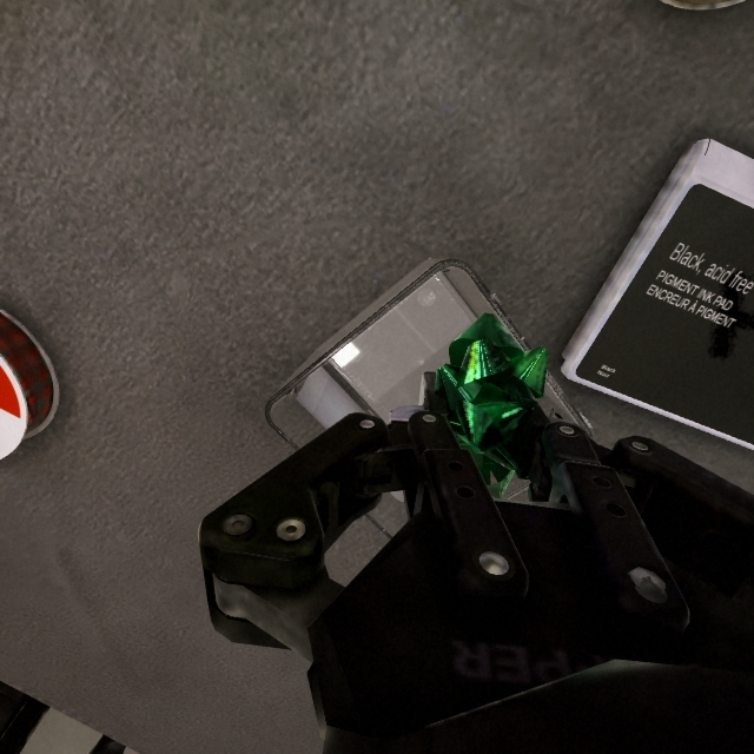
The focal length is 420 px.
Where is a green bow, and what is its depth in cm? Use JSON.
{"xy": [478, 432], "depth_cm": 13.2}
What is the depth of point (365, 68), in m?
0.187
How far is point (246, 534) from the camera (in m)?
0.078
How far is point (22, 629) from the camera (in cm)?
34.8
